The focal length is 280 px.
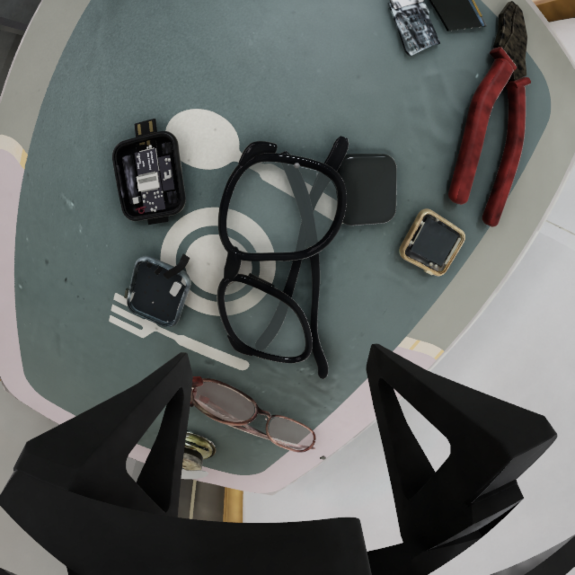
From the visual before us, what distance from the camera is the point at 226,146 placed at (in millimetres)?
138

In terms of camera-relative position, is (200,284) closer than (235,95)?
No

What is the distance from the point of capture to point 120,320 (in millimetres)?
185

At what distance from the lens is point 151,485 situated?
75mm

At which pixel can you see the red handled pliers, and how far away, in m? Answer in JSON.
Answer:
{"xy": [505, 66], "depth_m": 0.101}

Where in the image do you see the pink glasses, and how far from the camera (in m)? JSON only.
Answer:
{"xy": [234, 406], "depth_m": 0.212}

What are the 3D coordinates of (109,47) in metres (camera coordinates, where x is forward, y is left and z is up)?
(0.099, 0.103, 0.138)

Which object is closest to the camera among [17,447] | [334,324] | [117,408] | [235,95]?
[117,408]

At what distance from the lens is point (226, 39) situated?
0.354ft

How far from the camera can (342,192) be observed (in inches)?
5.48

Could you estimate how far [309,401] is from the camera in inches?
9.29

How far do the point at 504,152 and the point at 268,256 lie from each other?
17.4 cm

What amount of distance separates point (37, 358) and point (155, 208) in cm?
21.8

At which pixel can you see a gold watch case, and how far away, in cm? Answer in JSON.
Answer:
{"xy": [436, 252], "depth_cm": 16.6}

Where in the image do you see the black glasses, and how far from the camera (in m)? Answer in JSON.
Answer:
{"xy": [282, 216], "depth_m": 0.148}

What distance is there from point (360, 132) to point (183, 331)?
0.564ft

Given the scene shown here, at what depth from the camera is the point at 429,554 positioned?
5.1 cm

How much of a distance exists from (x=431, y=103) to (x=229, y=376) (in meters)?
0.239

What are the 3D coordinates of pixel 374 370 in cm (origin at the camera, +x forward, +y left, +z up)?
(10.7, -3.5, -3.3)

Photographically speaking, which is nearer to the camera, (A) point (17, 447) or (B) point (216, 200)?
(B) point (216, 200)

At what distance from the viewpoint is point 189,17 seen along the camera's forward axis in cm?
9.8
